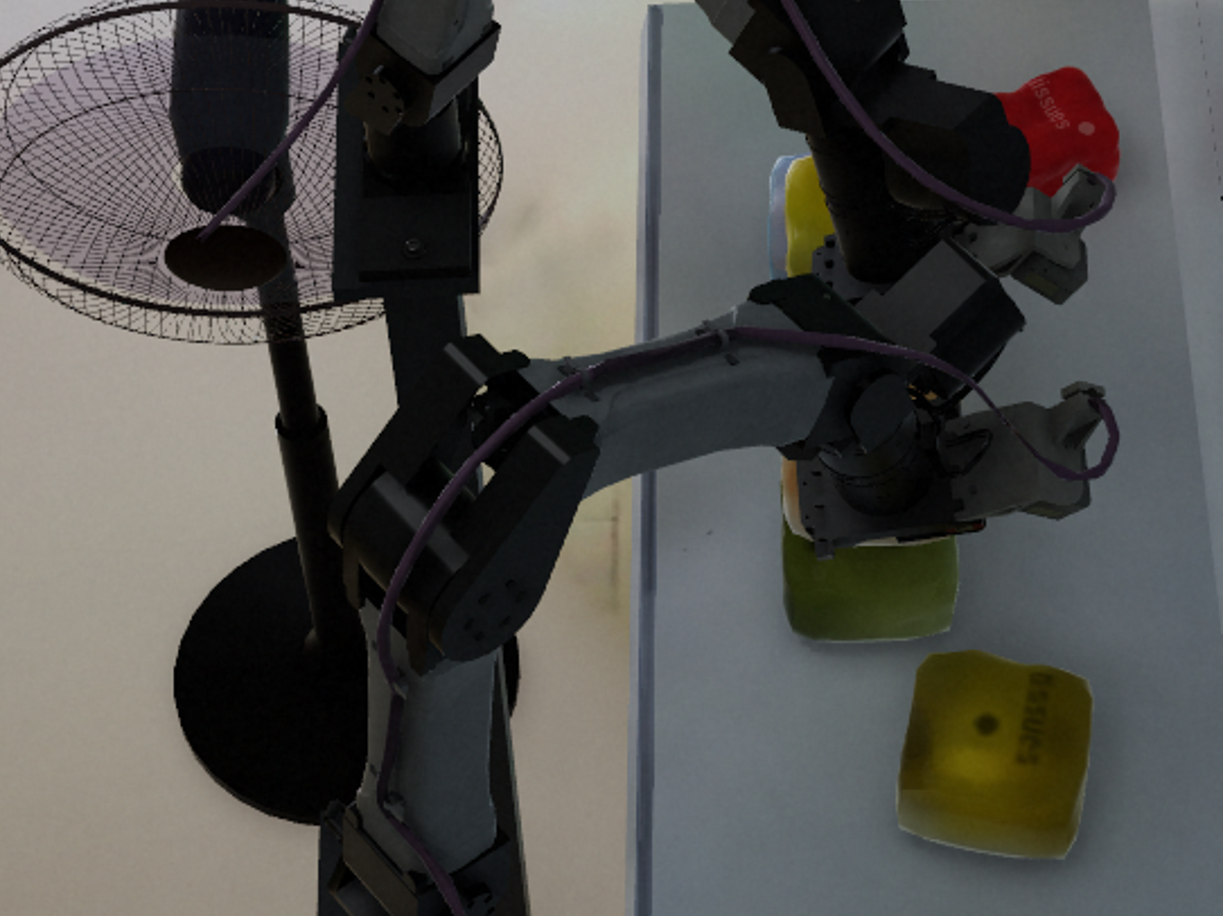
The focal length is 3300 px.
How far apart, point to point, are the tissue pack at (1009, 759) and the black wire floor fan at (289, 754) (m)? Number only.
=> 1.48
Do you know how wide the tissue pack at (1009, 759) is (m)? Number only.
=> 0.10
